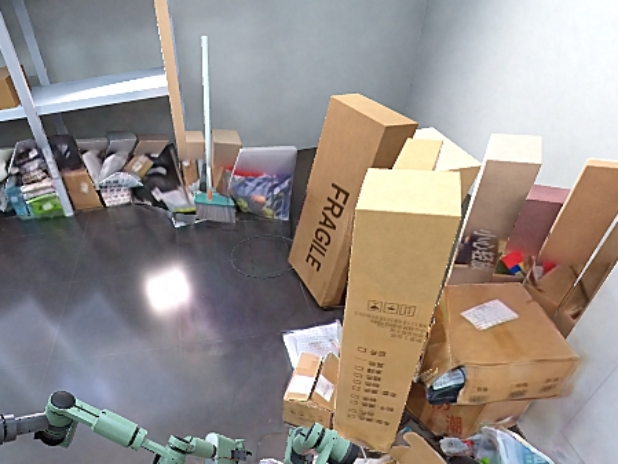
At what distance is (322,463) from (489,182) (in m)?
1.01

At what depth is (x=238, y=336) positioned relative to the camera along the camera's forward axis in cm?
173.6

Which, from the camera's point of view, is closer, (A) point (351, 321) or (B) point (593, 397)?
(A) point (351, 321)

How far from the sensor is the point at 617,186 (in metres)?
1.27

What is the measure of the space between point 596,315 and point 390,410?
52.8 centimetres

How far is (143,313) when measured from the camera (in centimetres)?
182.7

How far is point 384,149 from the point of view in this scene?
1641mm

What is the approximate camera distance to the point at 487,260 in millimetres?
1613

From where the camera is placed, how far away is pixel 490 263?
63.59 inches

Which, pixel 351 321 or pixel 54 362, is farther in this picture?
pixel 54 362

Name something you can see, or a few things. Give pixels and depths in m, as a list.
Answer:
- tall printed cardboard box [420, 238]: 0.932 m

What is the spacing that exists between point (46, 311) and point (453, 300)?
1768 millimetres

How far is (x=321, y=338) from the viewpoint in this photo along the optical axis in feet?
5.66

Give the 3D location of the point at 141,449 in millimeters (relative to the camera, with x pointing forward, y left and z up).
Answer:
(1219, 585, -756)

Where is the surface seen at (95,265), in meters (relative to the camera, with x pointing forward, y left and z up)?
(2.146, 1.223, -0.189)

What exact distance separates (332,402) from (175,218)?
161.1 centimetres

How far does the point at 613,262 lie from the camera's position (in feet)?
4.32
